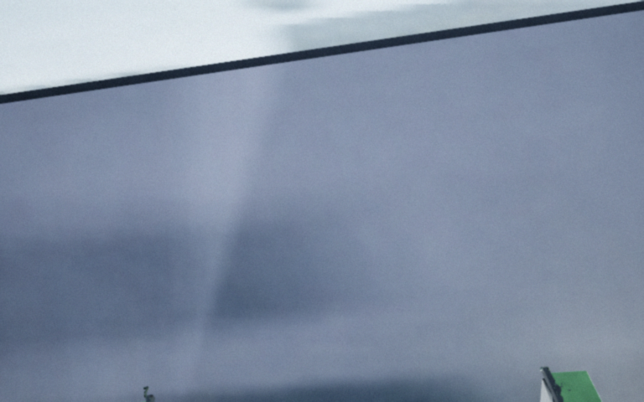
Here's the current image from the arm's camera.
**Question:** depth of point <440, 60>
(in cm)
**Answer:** About 21 cm.

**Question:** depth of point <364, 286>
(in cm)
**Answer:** About 21 cm.

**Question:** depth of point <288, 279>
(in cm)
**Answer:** About 21 cm.

